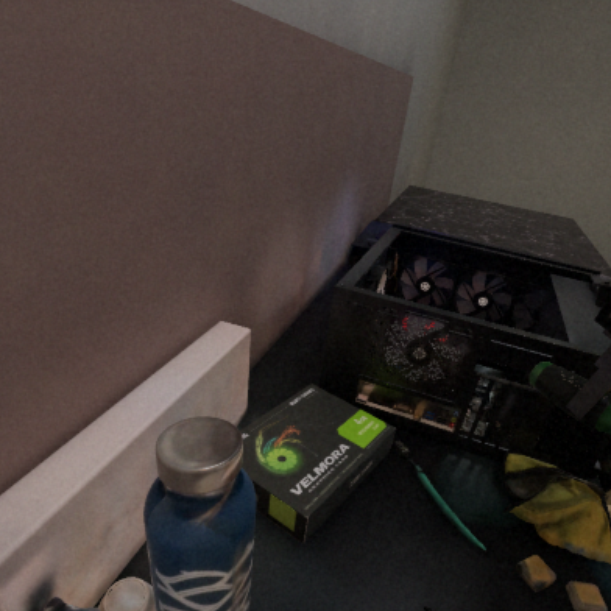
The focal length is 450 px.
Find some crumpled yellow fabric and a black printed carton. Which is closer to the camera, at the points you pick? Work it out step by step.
Crumpled yellow fabric: pixel (541, 483), depth ≈ 62.1 cm
Black printed carton: pixel (296, 473), depth ≈ 54.3 cm
Compare the depths: 54.3 < 62.1
Closer: black printed carton
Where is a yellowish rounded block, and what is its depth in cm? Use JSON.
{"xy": [530, 569], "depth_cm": 51.4}
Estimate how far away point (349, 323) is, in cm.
64.7
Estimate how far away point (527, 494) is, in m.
0.614
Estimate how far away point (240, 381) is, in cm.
62.5
